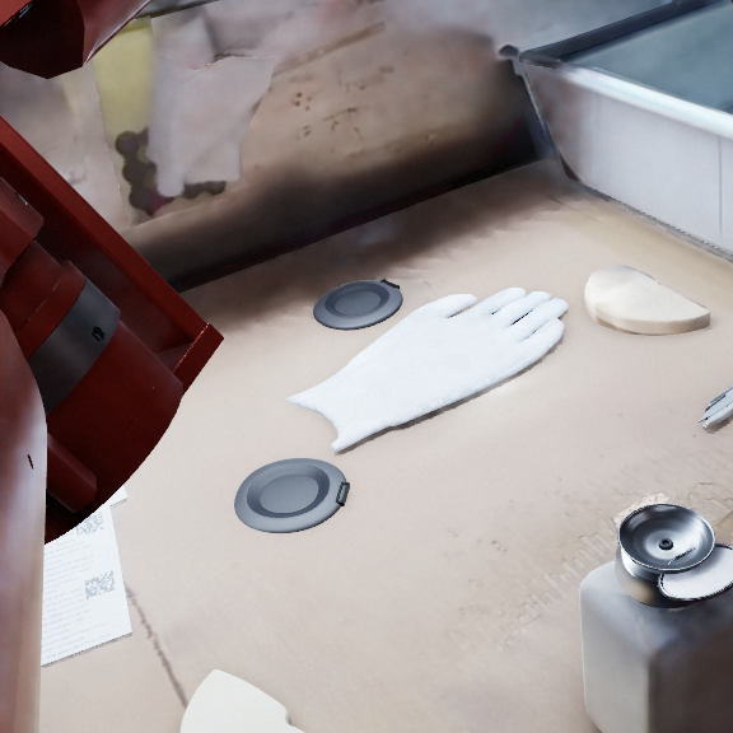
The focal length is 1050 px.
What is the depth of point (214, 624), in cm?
52.8
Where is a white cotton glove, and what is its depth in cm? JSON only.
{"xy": [368, 388], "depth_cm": 67.4}
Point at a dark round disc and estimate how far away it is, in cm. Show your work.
Location: (267, 498)
Edge pixels: (235, 495), (347, 495)
Size in the image = 347 - 235 = 112 px
Real size: about 6.6 cm
Depth = focal length * real size / size in the image = 1050 * 6.6 / 112 = 61.9 cm
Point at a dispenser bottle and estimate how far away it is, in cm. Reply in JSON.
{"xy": [639, 602], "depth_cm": 39.3}
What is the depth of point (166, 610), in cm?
54.0
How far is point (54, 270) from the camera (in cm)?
27.2
